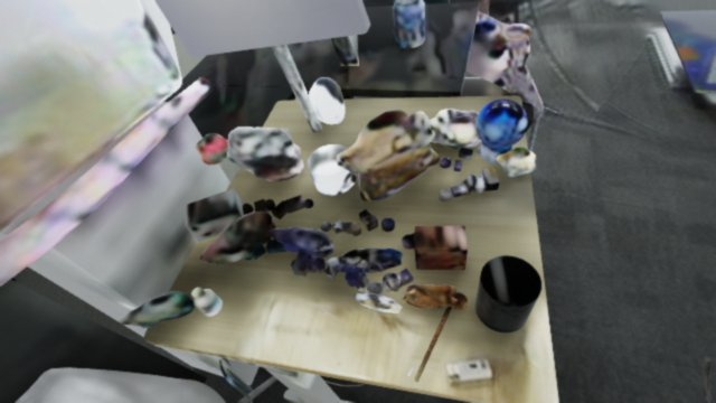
Q: What depth would a depth sensor at the camera report for the reddish-brown box near x=440, y=241?
A: 0.58 metres or so.
Q: Estimate the distance between the camera and the black cylindrical container near x=520, y=289.
A: That's 0.47 metres.
Q: Tell me the distance from the viewpoint to the crumpled orange-brown wrapper near x=431, y=300.
A: The crumpled orange-brown wrapper near x=431, y=300 sits about 0.56 metres away.
Q: depth of the point at x=368, y=391
A: Roughly 1.24 metres.
Q: Determine whether the point at x=432, y=400 is positioned farther from the camera than the point at x=199, y=397. (yes/no)
A: Yes.
Q: I want to know how far the point at x=651, y=308 is from the camera.
A: 1.26 metres.
Q: Say whether the point at x=648, y=336 sits closer to the lens than the point at x=628, y=231 does. (yes/no)
A: Yes.
Q: The point at x=686, y=298 is how far from the camera?
A: 1.26 metres, roughly.
